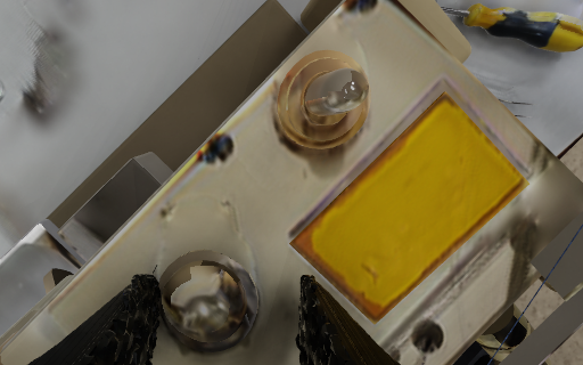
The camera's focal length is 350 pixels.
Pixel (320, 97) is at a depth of 3.0 inches.
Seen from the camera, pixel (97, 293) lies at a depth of 3.6 inches.
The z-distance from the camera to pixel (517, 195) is 4.4 inches.
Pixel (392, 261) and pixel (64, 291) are 3.6 inches apart.
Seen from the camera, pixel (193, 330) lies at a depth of 3.5 inches.
